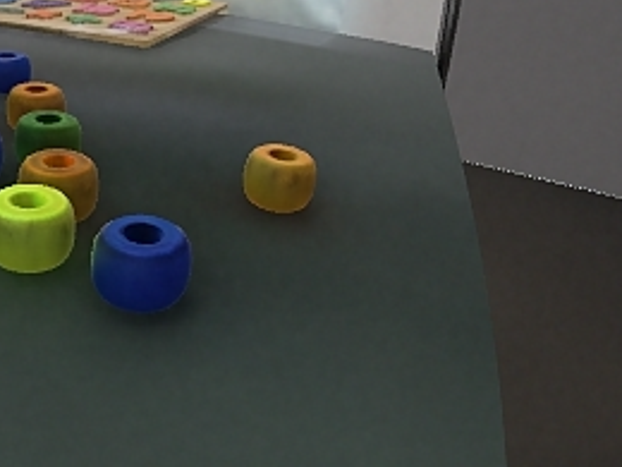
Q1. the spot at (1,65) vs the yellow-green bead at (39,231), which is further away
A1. The spot at (1,65), by depth.

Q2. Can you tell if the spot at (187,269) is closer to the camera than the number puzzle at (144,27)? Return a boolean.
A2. True

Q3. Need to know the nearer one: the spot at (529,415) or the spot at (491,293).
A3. The spot at (529,415), I think.

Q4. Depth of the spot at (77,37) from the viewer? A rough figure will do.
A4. It's about 44 cm away.

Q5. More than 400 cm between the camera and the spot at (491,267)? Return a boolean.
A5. False

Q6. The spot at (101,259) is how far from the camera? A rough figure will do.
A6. It's roughly 16 cm from the lens.

